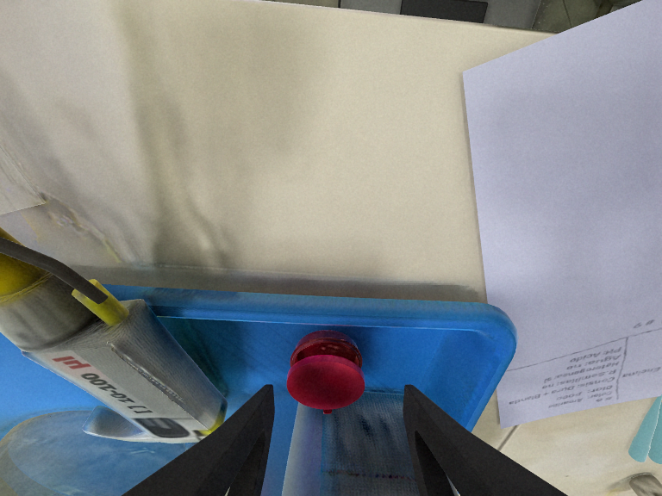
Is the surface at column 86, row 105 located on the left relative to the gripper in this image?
Yep.
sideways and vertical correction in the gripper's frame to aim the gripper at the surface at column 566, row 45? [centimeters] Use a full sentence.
It's 6.7 cm right and 12.1 cm up in the gripper's frame.
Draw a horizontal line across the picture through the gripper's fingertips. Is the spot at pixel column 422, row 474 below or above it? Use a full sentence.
In the picture, the spot at pixel column 422, row 474 is below the gripper's fingertips.
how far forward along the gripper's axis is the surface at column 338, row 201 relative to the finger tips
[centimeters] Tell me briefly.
1.9 cm along the approach axis.
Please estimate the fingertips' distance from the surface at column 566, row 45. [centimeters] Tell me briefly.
It measures 13.8 cm.
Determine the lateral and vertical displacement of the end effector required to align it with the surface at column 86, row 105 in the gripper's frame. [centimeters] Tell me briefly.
Shift 8.3 cm left and 10.5 cm up.
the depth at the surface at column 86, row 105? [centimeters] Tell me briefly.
About 8.8 cm.
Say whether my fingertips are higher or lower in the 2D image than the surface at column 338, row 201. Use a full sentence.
The fingertips are lower in the 2D image.
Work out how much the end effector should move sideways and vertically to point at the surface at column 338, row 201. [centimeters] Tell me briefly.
Adjust 0.0 cm left and 7.3 cm up.
